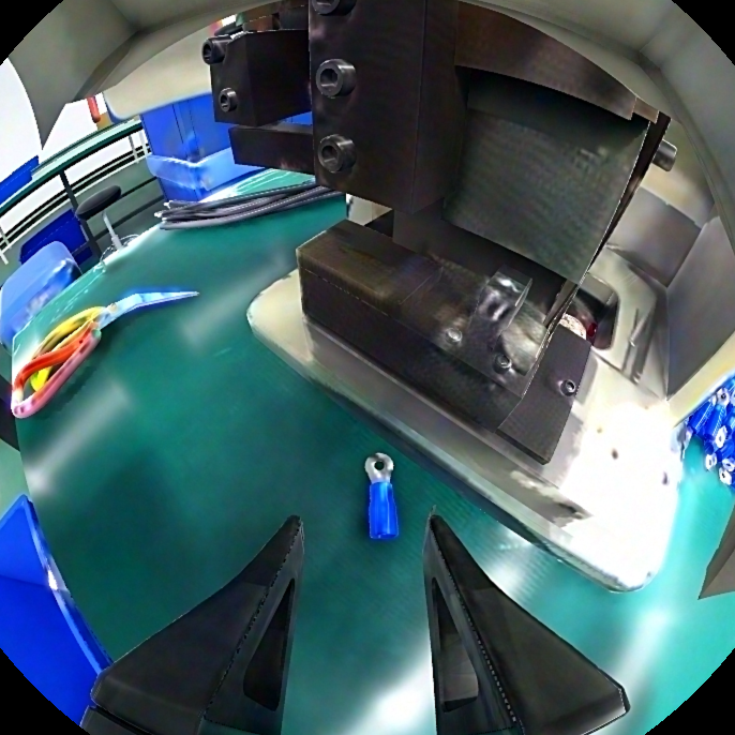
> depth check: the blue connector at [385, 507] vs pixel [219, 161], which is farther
pixel [219, 161]
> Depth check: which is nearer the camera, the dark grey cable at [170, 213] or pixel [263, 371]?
pixel [263, 371]
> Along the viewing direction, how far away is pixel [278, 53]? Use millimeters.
66
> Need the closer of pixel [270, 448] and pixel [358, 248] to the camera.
pixel [358, 248]
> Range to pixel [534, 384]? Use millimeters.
125
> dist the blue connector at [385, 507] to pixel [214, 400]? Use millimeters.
114
